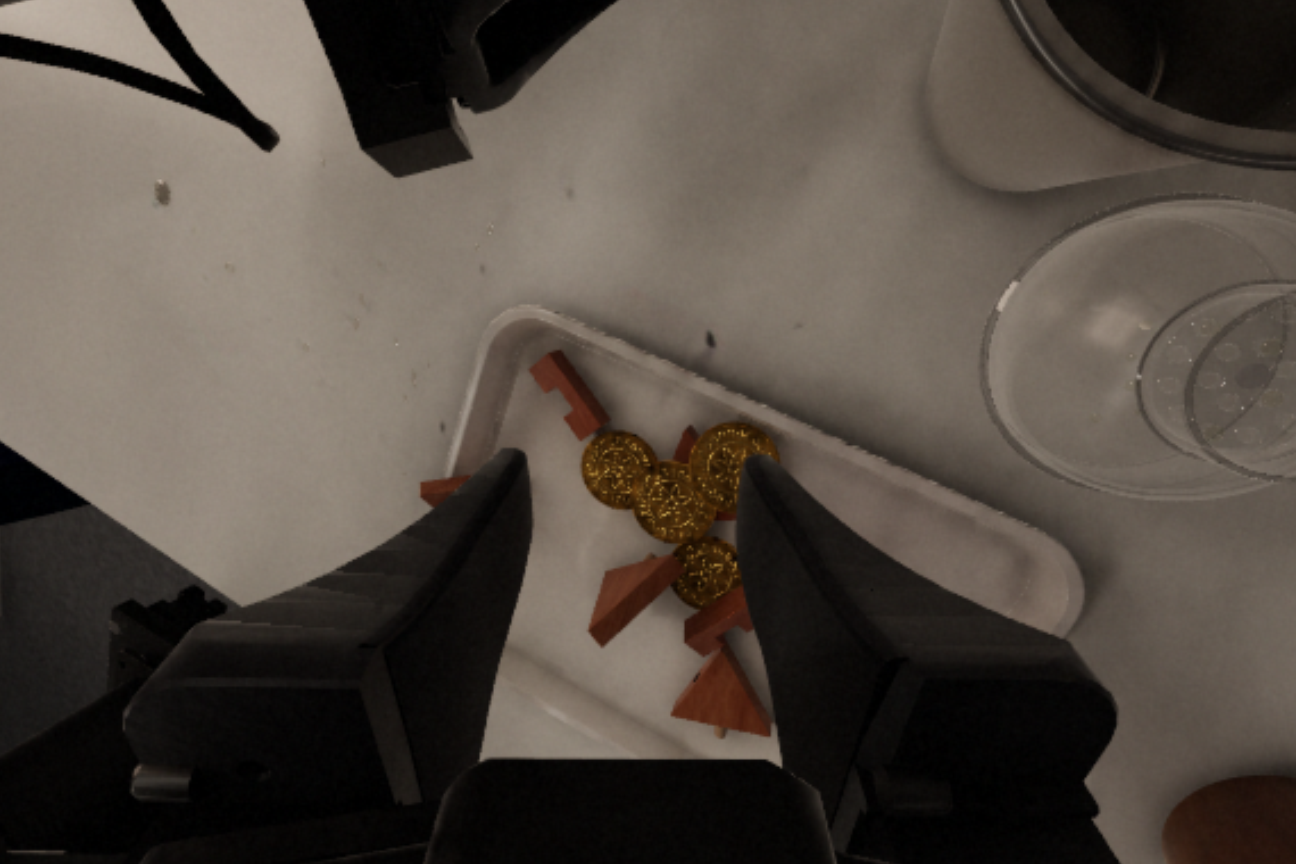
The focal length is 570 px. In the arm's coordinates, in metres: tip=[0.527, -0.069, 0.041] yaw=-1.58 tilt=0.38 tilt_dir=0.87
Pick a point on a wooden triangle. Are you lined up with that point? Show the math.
Wooden triangle: at (630, 594)
Going straight down, the gripper lands at: (713, 400)
Error right in the picture ≈ -0.022 m
Error up in the picture ≈ -0.072 m
Picture right, in the arm's axes = (cos(yaw), sin(yaw)) = (cos(-1.58), sin(-1.58)) = (-0.009, -1.000)
Picture up, in the arm's axes = (-sin(yaw), cos(yaw)) = (1.000, -0.009)
Move = error right * picture right + error up * picture up = -0.022 * (-0.009, -1.000) + (-0.072) * (1.000, -0.009) = (-0.072, 0.023) m
New position = tip + move = (0.527, -0.069) + (-0.072, 0.023) = (0.455, -0.046) m
Length of the move = sqrt((-0.072)^2 + 0.023^2) = 0.076 m
Lined up (within 0.02 m)? 0.076 >= 0.02, so no
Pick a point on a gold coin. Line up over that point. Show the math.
Gold coin: at (669, 521)
Going straight down, the gripper lands at: (713, 400)
Error right in the picture ≈ -0.014 m
Error up in the picture ≈ -0.049 m
Picture right, in the arm's axes = (cos(yaw), sin(yaw)) = (cos(-1.58), sin(-1.58)) = (-0.009, -1.000)
Picture up, in the arm's axes = (-sin(yaw), cos(yaw)) = (1.000, -0.009)
Move = error right * picture right + error up * picture up = -0.014 * (-0.009, -1.000) + (-0.049) * (1.000, -0.009) = (-0.049, 0.014) m
New position = tip + move = (0.527, -0.069) + (-0.049, 0.014) = (0.478, -0.055) m
Length of the move = sqrt((-0.049)^2 + 0.014^2) = 0.051 m
Already lined up (within 0.02 m)? 0.051 >= 0.02, so no
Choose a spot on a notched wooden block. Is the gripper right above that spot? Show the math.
Notched wooden block: at (708, 630)
Going straight down, the gripper lands at: (713, 400)
Error right in the picture ≈ 0.006 m
Error up in the picture ≈ -0.092 m
Picture right, in the arm's axes = (cos(yaw), sin(yaw)) = (cos(-1.58), sin(-1.58)) = (-0.009, -1.000)
Picture up, in the arm's axes = (-sin(yaw), cos(yaw)) = (1.000, -0.009)
Move = error right * picture right + error up * picture up = 0.006 * (-0.009, -1.000) + (-0.092) * (1.000, -0.009) = (-0.092, -0.005) m
New position = tip + move = (0.527, -0.069) + (-0.092, -0.005) = (0.435, -0.074) m
Length of the move = sqrt((-0.092)^2 + (-0.005)^2) = 0.092 m
Lined up (within 0.02 m)? 0.092 >= 0.02, so no
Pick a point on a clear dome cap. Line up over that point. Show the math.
Clear dome cap: at (1140, 278)
Going straight down, the gripper lands at: (713, 400)
Error right in the picture ≈ 0.108 m
Error up in the picture ≈ 0.048 m
Picture right, in the arm's axes = (cos(yaw), sin(yaw)) = (cos(-1.58), sin(-1.58)) = (-0.009, -1.000)
Picture up, in the arm's axes = (-sin(yaw), cos(yaw)) = (1.000, -0.009)
Move = error right * picture right + error up * picture up = 0.108 * (-0.009, -1.000) + 0.048 * (1.000, -0.009) = (0.047, -0.108) m
New position = tip + move = (0.527, -0.069) + (0.047, -0.108) = (0.574, -0.177) m
Length of the move = sqrt(0.047^2 + (-0.108)^2) = 0.118 m
Already lined up (within 0.02 m)? 0.118 >= 0.02, so no
